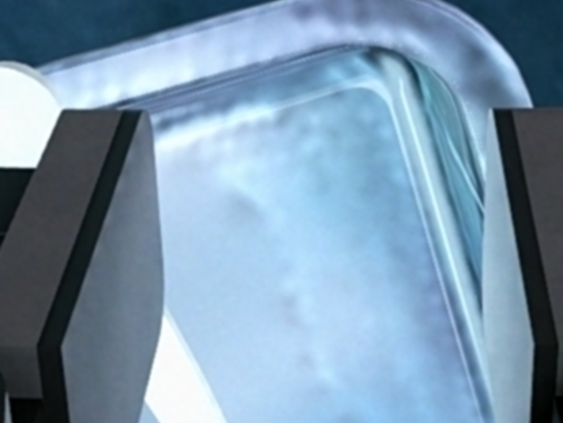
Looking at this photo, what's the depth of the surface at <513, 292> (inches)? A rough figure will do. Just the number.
5
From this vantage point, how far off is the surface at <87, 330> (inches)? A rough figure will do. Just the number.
4
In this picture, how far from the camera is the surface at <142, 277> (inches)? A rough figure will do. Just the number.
5
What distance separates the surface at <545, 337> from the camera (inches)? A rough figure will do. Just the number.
4
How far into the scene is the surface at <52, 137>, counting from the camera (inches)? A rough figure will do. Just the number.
5
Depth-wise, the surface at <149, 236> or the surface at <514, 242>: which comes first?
surface at <514, 242>
